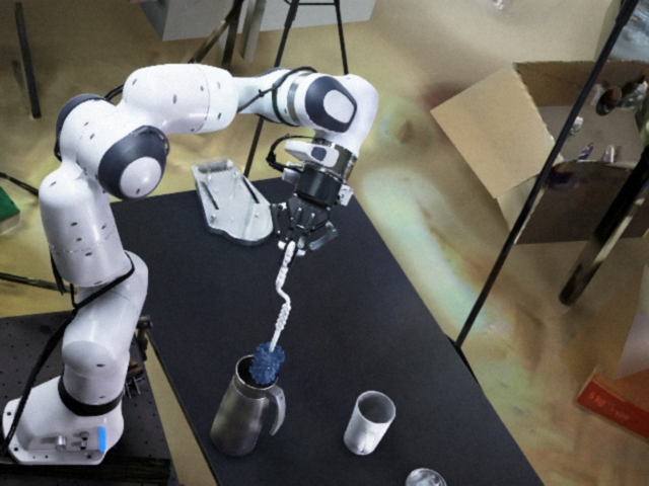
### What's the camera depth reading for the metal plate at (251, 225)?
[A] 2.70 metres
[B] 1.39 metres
A

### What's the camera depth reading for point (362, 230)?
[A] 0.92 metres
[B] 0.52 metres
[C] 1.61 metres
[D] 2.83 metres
D

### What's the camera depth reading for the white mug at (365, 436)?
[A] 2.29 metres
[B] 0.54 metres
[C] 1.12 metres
A

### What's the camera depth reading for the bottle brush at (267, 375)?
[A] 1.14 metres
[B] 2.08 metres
B

